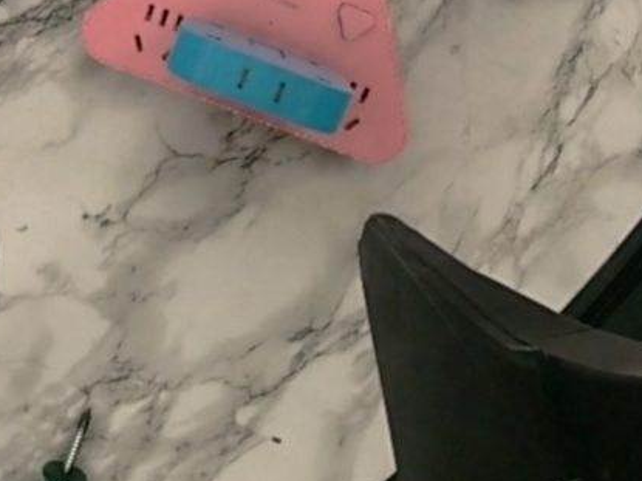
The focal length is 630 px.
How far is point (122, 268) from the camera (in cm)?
30.9
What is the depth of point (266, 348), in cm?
31.8
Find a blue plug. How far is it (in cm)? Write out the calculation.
Position in the image: (325, 88)
Endpoints: (173, 42), (347, 108)
Span in the image = √((347 − 173)² + (108 − 42)²) = 186 px
Actual span ≈ 6.3 cm
Depth = focal length × actual span ÷ span in the image = 630 × 6.3 ÷ 186 = 21.3 cm
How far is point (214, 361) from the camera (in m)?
0.318
